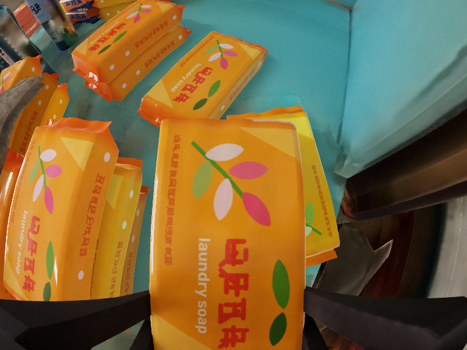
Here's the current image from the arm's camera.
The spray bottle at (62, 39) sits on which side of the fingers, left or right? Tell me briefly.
The spray bottle at (62, 39)? left.
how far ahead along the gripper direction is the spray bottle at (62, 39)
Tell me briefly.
About 5.0 inches.
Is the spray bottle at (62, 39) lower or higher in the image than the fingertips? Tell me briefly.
The spray bottle at (62, 39) is higher in the image.
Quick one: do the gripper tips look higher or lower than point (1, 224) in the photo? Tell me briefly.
In the photo, the gripper tips appear lower than point (1, 224).
